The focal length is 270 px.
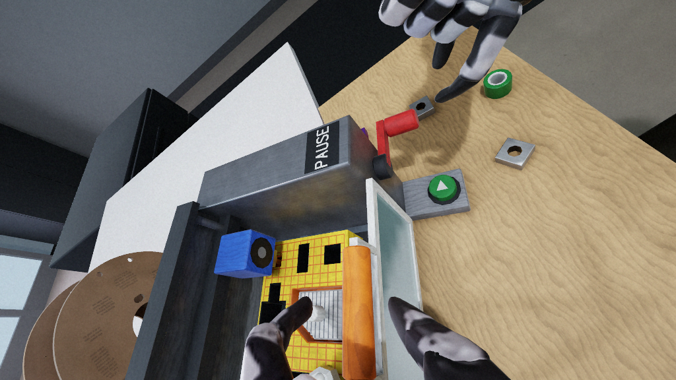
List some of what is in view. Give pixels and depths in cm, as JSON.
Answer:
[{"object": "green ring", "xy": [499, 80], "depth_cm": 33.5}, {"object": "square nut", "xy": [522, 146], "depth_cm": 28.7}]

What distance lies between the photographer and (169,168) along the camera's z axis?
752 mm

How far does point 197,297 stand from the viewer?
0.883 ft

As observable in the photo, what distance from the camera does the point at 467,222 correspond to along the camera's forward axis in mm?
296

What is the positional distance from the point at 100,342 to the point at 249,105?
52.7 centimetres

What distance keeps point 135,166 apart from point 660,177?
1.440 m

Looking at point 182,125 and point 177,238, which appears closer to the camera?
point 177,238

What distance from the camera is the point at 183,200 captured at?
0.639m

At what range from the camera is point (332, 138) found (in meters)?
0.225

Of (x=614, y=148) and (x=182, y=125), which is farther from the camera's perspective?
(x=182, y=125)

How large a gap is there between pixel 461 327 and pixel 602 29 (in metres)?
1.413

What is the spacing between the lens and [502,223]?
0.278 metres

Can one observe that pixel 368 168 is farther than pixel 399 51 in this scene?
No

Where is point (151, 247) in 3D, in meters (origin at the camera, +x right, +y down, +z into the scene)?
(-0.438, 0.136, 0.628)

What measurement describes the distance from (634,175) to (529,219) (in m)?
0.090

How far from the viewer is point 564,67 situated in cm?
105.2

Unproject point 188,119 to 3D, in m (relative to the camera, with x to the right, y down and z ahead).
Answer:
(-0.889, -0.422, 1.589)

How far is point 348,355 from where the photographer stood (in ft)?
0.459
